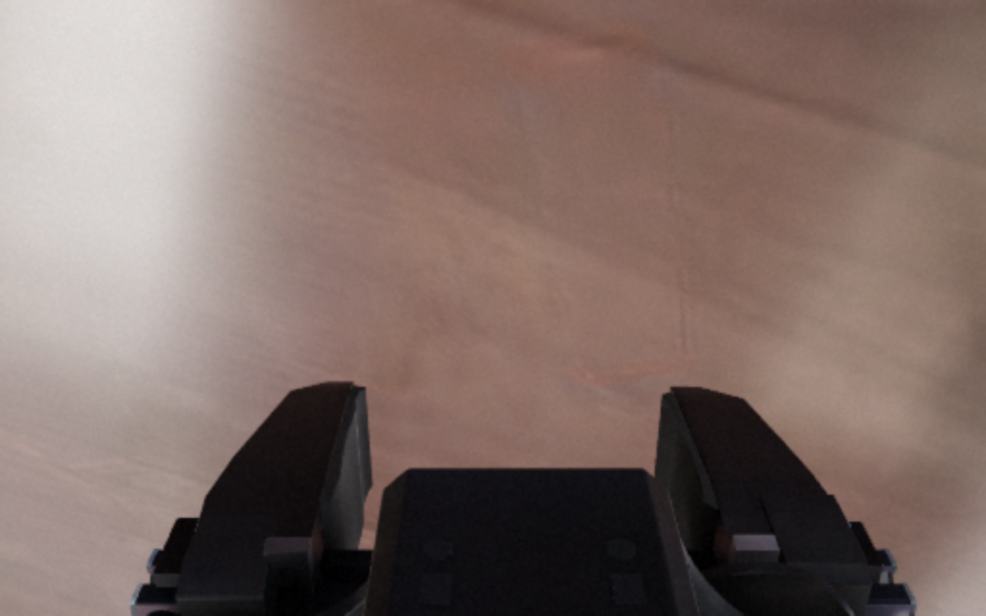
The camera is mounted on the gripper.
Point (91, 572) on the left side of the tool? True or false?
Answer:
true
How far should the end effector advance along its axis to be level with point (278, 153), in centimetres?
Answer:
12 centimetres
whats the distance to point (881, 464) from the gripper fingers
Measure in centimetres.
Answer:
20 centimetres
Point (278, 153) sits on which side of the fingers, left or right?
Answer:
left
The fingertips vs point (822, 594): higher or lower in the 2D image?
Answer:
higher
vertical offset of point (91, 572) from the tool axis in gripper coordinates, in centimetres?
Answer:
15 centimetres down
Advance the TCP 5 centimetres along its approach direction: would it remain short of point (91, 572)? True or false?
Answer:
true
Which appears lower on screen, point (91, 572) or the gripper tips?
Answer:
point (91, 572)
